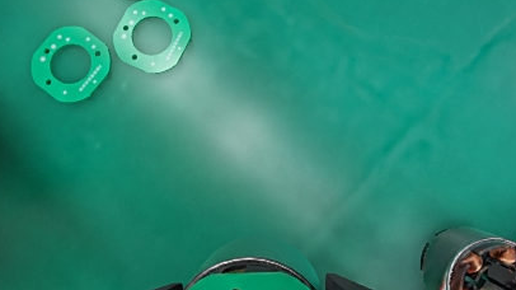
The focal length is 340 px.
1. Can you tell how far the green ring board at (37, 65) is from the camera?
Approximately 19.2 cm.
